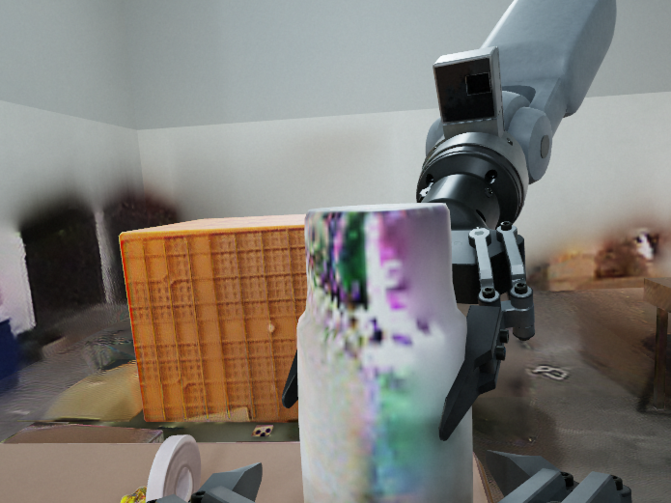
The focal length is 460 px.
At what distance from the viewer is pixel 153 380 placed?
1018 mm

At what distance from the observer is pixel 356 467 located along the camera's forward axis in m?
0.159

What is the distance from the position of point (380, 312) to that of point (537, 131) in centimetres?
26.7

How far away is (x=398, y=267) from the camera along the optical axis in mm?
154

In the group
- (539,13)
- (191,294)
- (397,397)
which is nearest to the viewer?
(397,397)

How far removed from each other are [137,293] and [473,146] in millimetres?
887

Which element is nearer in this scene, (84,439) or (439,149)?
(439,149)

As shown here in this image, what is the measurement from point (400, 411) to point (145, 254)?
0.937m

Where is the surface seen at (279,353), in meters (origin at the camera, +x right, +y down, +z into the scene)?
(-0.118, 0.217, 0.970)

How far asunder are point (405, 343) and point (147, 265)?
3.080ft

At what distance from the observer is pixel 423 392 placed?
155 mm

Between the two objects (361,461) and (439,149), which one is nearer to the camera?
(361,461)

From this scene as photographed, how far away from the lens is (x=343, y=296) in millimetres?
159

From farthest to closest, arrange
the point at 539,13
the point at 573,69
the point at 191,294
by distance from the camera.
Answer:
the point at 191,294
the point at 539,13
the point at 573,69

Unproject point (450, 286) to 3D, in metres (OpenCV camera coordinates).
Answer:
(0.044, 0.013, 0.172)

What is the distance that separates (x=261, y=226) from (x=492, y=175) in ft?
2.325

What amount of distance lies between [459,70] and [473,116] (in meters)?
0.032

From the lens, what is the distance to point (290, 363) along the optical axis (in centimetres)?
96.9

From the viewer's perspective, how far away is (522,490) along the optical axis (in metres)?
0.120

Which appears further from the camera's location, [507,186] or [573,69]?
[573,69]

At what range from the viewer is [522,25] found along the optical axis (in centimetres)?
42.8

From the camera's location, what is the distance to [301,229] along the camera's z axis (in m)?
0.932

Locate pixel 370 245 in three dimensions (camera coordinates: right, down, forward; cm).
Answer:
(1.2, -0.2, 15.3)
